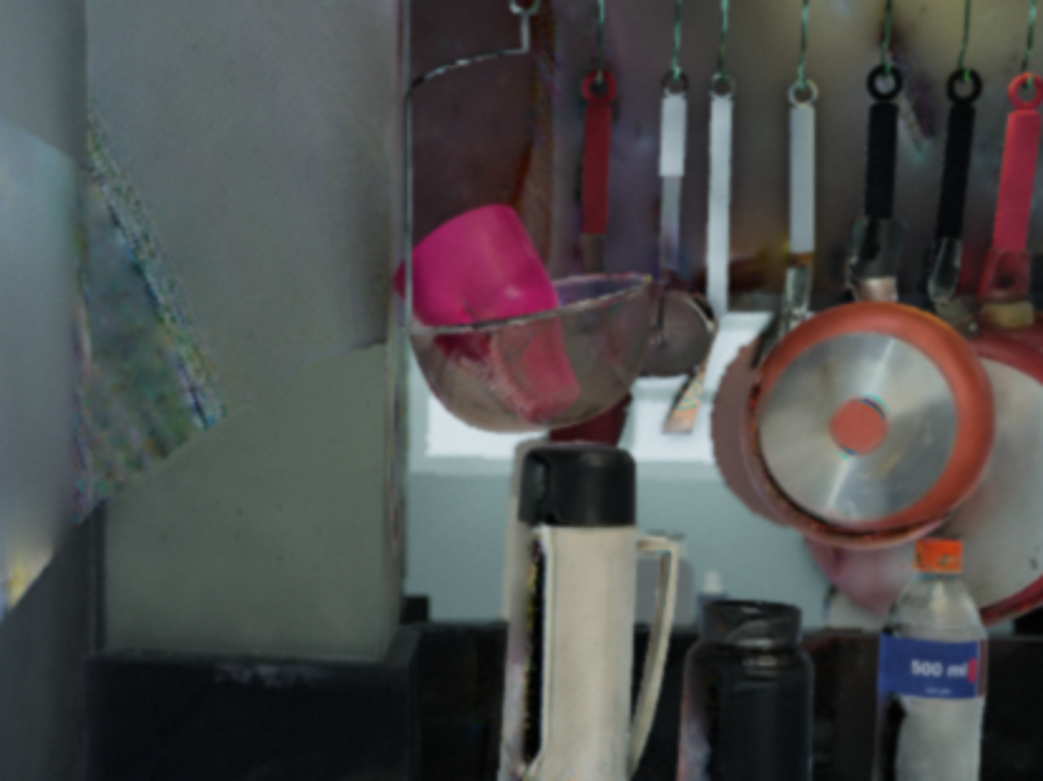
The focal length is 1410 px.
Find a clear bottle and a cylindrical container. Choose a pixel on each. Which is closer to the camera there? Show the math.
Clear bottle: pixel (926, 737), depth ≈ 94.1 cm
Cylindrical container: pixel (755, 732), depth ≈ 78.3 cm
Depths: 78.3 < 94.1
Answer: cylindrical container
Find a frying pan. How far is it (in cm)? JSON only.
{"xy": [840, 385], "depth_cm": 91.9}
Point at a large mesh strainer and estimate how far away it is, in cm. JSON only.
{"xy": [534, 387], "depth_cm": 85.2}
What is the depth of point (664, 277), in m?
0.979
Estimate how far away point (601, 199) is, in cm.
98.5
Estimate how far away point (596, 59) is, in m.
0.983
